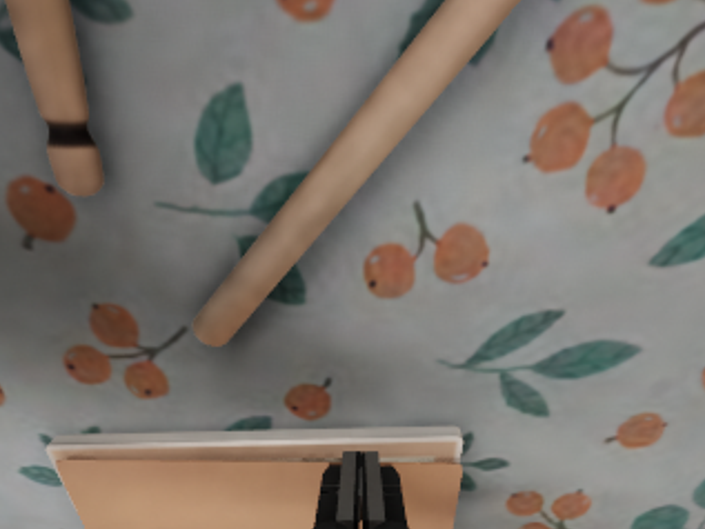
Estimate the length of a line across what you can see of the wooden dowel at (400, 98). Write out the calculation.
Real size ~ 1.6 cm
Edge pixels: (380, 81), (421, 115)
Apparent size = sqrt((421 - 380)**2 + (115 - 81)**2) = 53 px
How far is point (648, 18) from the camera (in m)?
0.13
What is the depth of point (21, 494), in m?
0.24
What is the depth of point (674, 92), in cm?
14.1
